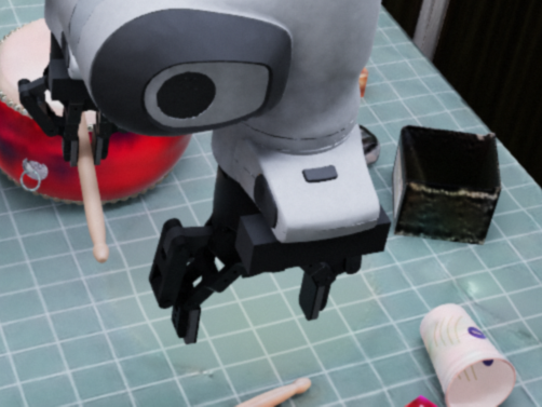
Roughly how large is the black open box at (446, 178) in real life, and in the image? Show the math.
Actual size: about 13.2 cm
Edge pixels: (441, 240), (451, 130)
Size in pixels = sqrt((451 - 441)^2 + (240 - 130)^2) = 110 px
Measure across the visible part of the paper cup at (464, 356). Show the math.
Actual size: about 6.3 cm
Edge pixels: (434, 368), (494, 346)
Size in pixels = sqrt((494 - 434)^2 + (368 - 346)^2) = 64 px
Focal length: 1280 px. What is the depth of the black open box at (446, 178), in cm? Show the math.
Depth = focal length * actual size / size in pixels = 1280 * 13.2 / 110 = 153.6 cm
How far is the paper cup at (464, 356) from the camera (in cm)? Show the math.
Depth = focal length * actual size / size in pixels = 1280 * 6.3 / 64 = 126.0 cm
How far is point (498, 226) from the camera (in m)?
1.509
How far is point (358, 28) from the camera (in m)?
0.728
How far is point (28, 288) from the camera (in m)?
1.317
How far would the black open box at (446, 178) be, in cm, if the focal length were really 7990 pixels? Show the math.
Depth = focal length * actual size / size in pixels = 7990 * 13.2 / 110 = 958.8 cm
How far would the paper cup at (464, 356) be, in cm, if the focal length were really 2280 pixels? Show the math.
Depth = focal length * actual size / size in pixels = 2280 * 6.3 / 64 = 224.4 cm
